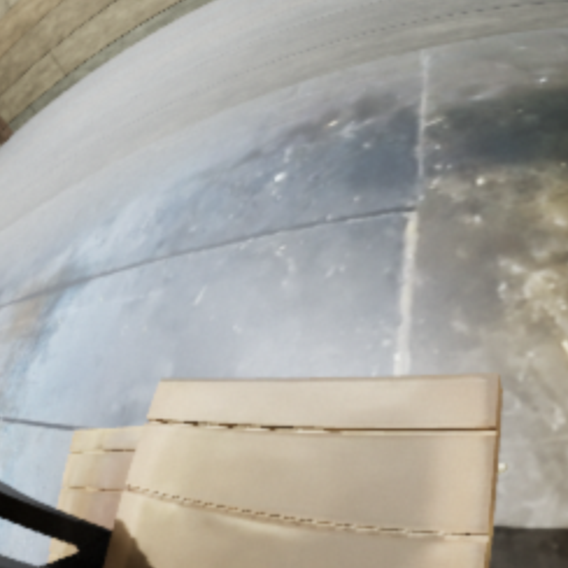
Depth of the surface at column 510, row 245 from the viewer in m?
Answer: 0.234 meters.
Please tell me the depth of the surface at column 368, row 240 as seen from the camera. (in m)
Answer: 0.289 meters.
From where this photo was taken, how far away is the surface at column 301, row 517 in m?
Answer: 0.106 meters.
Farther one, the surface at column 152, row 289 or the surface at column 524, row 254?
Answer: The surface at column 152, row 289.
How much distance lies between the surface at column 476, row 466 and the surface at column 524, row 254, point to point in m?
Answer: 0.173 meters.
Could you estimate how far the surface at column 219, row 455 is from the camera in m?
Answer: 0.134 meters.
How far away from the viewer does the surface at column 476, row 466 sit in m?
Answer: 0.091 meters.
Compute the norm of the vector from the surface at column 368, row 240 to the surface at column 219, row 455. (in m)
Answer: 0.191 meters.
